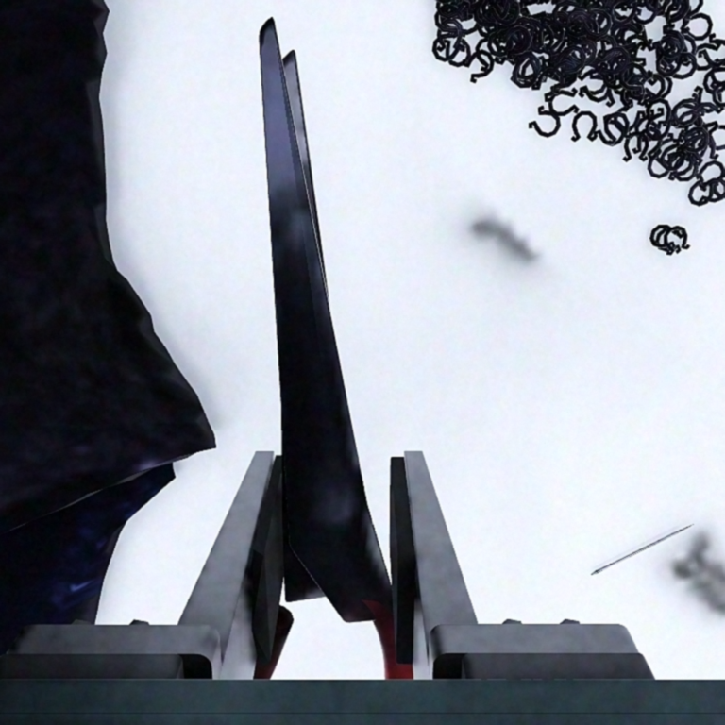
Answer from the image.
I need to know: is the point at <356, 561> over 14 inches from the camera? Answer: No
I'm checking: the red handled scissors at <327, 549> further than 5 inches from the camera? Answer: Yes
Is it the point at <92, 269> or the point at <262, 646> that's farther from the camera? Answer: The point at <92, 269>
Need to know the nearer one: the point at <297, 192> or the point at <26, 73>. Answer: The point at <297, 192>
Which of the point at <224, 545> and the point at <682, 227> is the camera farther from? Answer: The point at <682, 227>
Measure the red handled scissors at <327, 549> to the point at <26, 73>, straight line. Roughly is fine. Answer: 5 inches
